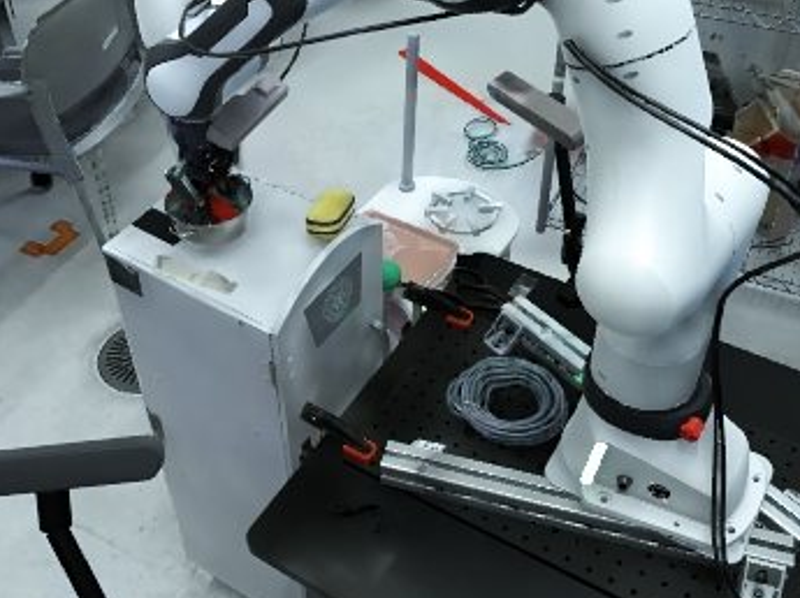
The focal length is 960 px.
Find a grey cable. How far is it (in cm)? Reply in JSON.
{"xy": [541, 378], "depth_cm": 125.4}
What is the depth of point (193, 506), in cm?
168.9
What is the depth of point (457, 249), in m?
1.80
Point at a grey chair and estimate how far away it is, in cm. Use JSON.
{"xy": [42, 103], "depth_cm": 205.4}
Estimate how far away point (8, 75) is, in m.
2.39
